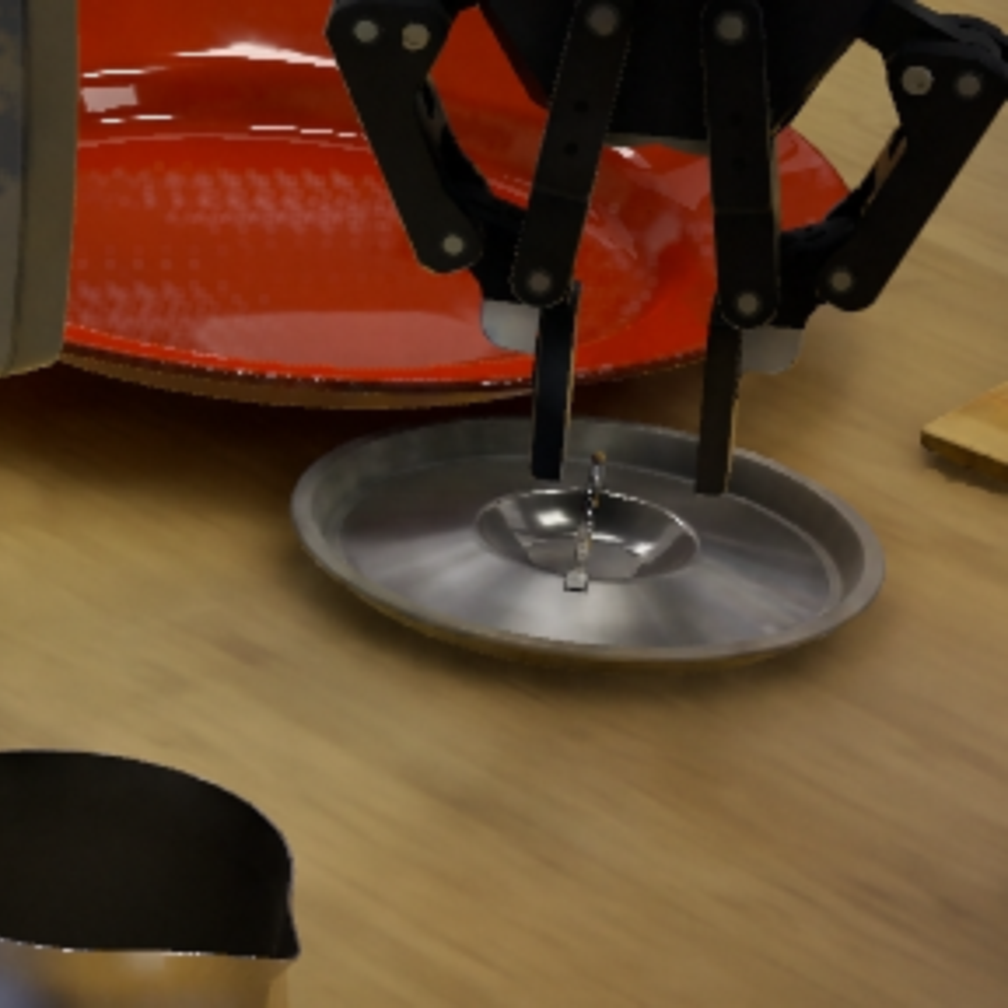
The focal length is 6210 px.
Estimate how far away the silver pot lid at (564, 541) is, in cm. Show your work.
Physical size ≈ 12.0 cm
Edge pixels: (291, 514), (885, 573)
Apparent size = √((885 - 291)² + (573 - 514)²) = 597 px
Distance = focal length × physical size / apparent size = 6210 × 12.0 / 597 = 124.8 cm
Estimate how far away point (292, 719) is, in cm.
119.0
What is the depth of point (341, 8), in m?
1.220
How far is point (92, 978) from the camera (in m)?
0.923
